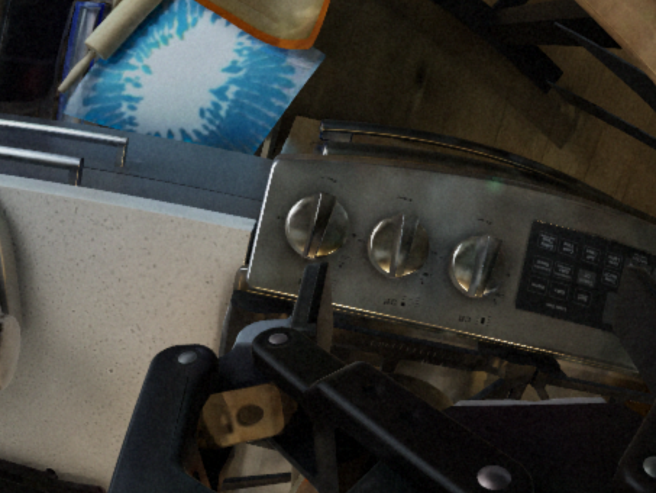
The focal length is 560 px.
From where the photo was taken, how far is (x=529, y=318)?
47.6cm

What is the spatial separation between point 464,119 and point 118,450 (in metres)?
1.101

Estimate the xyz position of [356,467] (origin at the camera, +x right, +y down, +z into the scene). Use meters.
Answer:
(0.005, 0.041, 0.099)

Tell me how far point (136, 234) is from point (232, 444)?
0.389m

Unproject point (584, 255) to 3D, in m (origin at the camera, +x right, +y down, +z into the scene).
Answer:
(0.240, 0.003, 0.489)

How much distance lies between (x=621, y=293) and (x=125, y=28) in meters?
1.022

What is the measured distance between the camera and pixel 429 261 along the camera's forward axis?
0.468 metres

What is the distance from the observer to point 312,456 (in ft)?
0.366

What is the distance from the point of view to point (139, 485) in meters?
0.077

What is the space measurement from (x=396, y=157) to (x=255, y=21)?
515 mm

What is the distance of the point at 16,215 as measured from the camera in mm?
460

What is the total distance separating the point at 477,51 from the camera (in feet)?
4.192

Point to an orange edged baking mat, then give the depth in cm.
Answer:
(275, 15), 96.5 cm

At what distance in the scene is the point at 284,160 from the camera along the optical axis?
459 millimetres

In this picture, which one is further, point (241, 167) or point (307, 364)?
point (241, 167)

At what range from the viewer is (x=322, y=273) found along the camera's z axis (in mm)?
146
